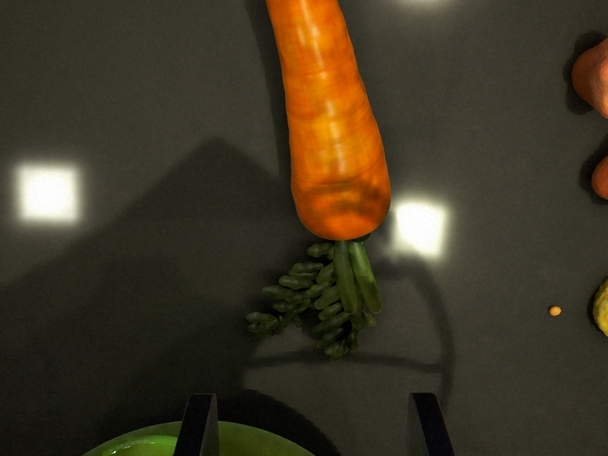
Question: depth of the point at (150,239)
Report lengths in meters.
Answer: 0.278 m.

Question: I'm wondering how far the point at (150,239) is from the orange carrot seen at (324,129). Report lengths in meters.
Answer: 0.108 m.

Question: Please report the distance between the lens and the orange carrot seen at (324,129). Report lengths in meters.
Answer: 0.214 m.

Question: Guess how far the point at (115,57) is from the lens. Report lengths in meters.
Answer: 0.250 m.

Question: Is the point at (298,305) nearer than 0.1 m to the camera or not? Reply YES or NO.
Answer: NO.

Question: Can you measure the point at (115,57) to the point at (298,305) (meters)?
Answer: 0.134 m.

